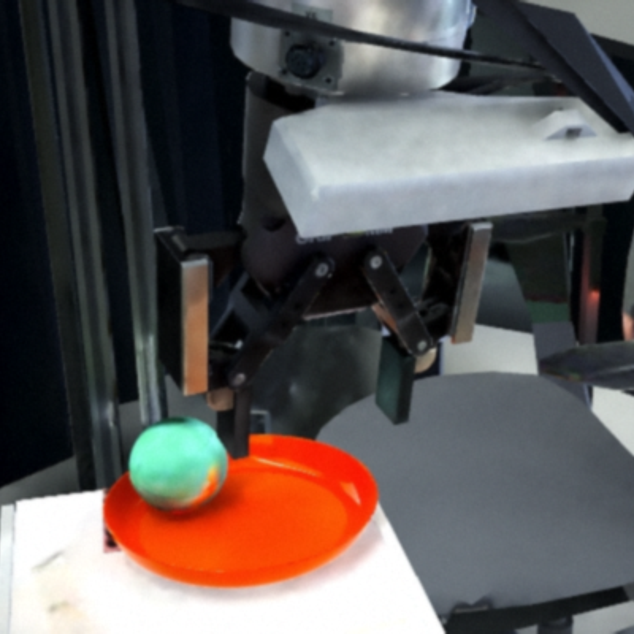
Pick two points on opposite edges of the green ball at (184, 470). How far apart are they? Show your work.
Physical size ≈ 6.6 cm
Edges: (144, 430), (212, 498)
Apparent size = √((212 - 144)² + (498 - 430)²) = 96 px
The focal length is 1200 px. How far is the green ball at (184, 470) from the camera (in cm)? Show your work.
Distance = focal length × physical size / apparent size = 1200 × 6.6 / 96 = 82.5 cm
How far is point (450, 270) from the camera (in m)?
0.54
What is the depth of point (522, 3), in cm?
38.8
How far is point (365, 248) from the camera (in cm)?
49.7
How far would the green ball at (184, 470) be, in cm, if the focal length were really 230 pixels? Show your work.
Distance = focal length × physical size / apparent size = 230 × 6.6 / 96 = 15.8 cm
